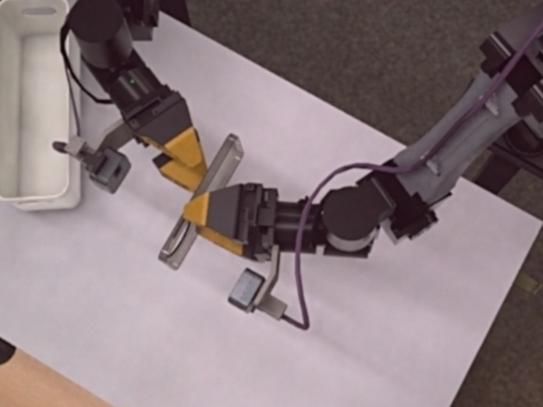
(1) point (x=58, y=402) or point (x=402, y=187) nearer to camera
Solution: point (x=402, y=187)
(2) I'm trying to figure out if point (x=122, y=100) or point (x=446, y=231) is closer to the camera. Which?
Solution: point (x=122, y=100)
(3) Would you say point (x=511, y=182) lies more than 99 centimetres from where the camera is?
Solution: yep
(4) Camera distance of point (x=388, y=390)? Roughly is fine.
Solution: approx. 109 centimetres
(5) Straight-line distance, point (x=402, y=187) to point (x=58, y=402)? Roughly is fine.
Solution: approx. 54 centimetres
(6) What is the distance between the camera and point (x=398, y=280)? Roughly is fine.
Solution: approx. 113 centimetres
